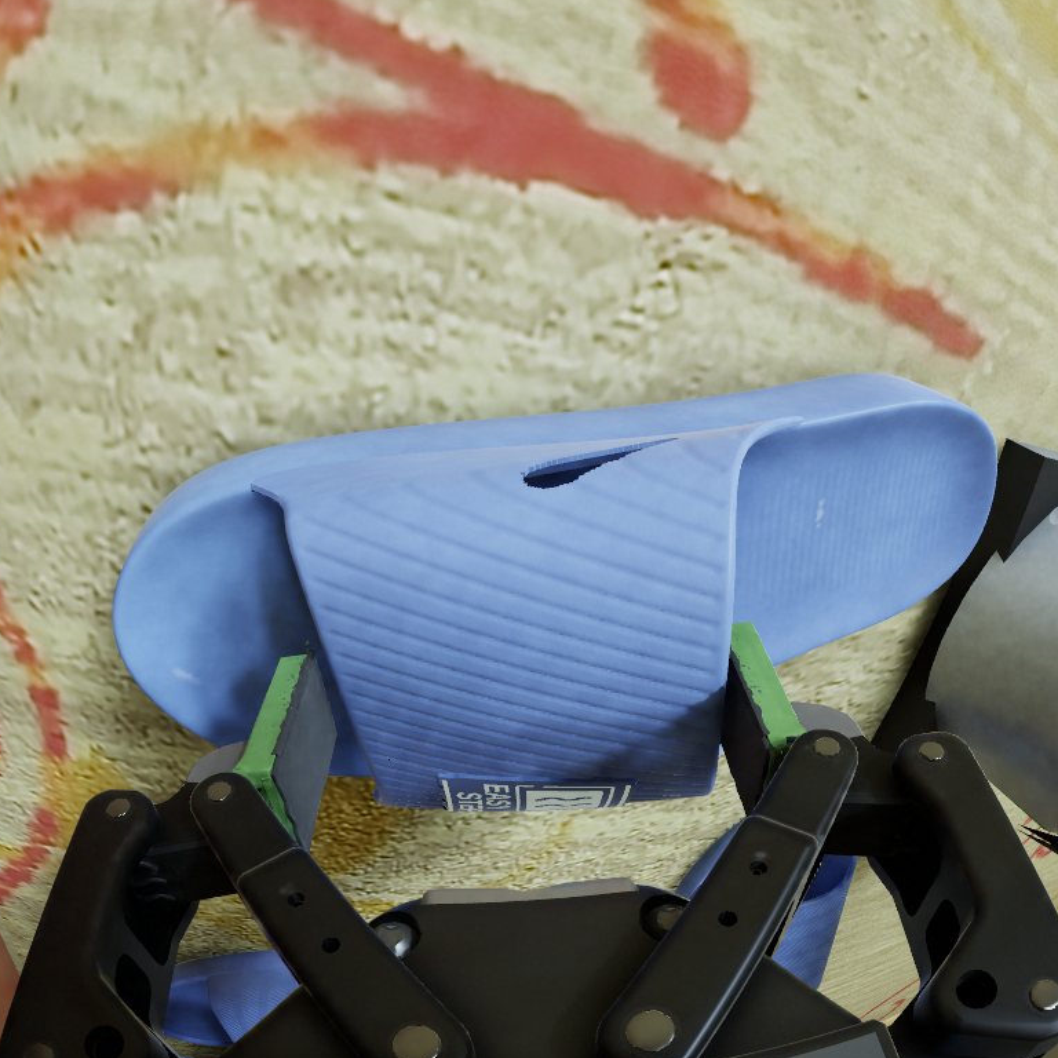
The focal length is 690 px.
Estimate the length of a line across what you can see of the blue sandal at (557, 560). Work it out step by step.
Actual size ≈ 9.9 cm
Edge pixels: (540, 414), (587, 808)
Apparent size = √((587 − 540)² + (808 − 414)²) = 397 px
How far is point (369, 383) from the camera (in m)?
0.176
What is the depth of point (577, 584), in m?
0.129
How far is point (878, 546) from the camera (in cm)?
21.0
